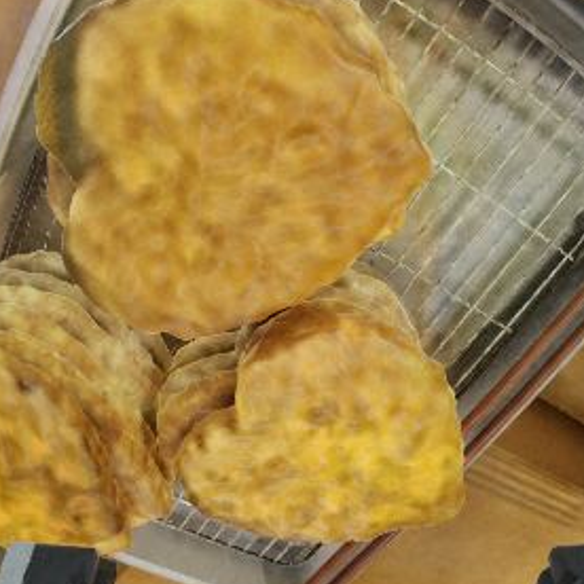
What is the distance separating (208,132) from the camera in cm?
19.6

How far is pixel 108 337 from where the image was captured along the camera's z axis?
28.2 centimetres

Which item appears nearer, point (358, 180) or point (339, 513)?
point (358, 180)

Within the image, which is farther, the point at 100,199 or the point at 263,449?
the point at 263,449

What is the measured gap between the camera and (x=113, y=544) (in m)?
0.277

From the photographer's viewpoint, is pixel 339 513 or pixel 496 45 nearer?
pixel 496 45

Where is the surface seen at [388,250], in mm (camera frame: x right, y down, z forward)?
(48, -21, 316)

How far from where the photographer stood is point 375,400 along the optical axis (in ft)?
0.792

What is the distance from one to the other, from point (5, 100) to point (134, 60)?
0.089m

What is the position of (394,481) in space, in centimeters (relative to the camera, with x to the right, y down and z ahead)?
(4.4, 8.1, 26.4)

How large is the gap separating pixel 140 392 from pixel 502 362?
0.191 metres

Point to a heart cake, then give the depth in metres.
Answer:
(240, 172), 0.204 metres

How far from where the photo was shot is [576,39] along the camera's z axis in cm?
24.4

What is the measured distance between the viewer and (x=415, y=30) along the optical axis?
26.1 cm

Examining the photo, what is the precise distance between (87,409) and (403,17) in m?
0.214

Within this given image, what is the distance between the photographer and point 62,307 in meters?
0.268

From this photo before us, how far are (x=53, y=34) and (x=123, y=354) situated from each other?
0.477 feet

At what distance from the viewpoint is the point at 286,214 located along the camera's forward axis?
21.2cm
